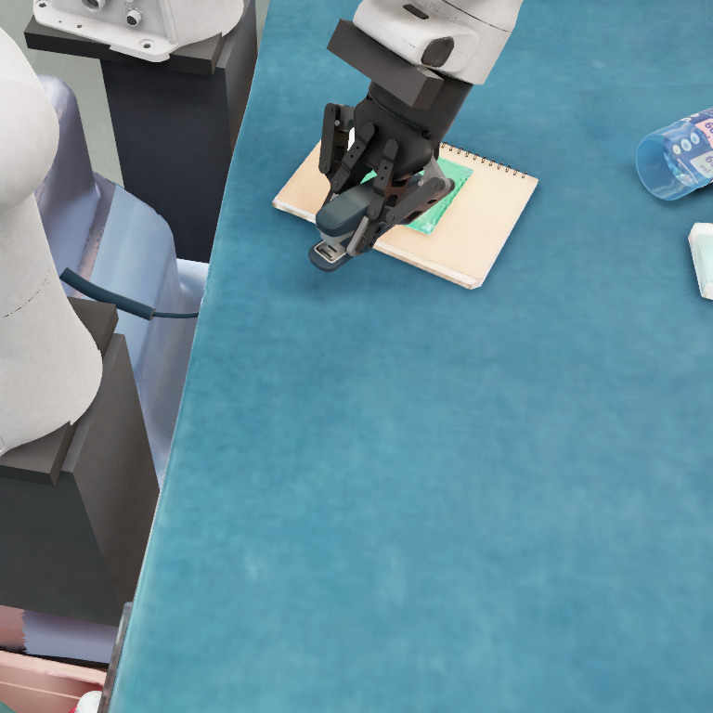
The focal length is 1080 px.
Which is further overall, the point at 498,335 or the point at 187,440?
the point at 498,335

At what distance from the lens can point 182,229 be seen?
1381 mm

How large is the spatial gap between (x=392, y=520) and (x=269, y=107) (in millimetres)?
484

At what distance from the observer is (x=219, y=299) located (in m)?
0.972

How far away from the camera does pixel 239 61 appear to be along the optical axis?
1.217 m

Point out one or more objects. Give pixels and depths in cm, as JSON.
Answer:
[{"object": "blue bottle", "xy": [675, 176], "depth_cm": 102.4}, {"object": "tan spiral notebook", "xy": [495, 210], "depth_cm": 103.8}]

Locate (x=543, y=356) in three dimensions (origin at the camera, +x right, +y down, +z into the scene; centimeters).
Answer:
(16.4, 0.0, 94.9)

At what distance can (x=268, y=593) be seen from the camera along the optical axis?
31.97 inches

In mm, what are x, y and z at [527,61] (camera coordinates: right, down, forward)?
(186, -320, 1177)

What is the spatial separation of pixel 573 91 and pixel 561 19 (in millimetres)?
121

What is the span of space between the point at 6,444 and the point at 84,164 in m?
0.414

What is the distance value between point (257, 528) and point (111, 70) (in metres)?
0.594

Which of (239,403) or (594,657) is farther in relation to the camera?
(239,403)

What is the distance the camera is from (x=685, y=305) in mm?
988

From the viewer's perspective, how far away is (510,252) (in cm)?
101.7

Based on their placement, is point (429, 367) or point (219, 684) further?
point (429, 367)

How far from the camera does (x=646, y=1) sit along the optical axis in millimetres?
1247

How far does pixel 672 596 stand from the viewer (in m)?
0.824
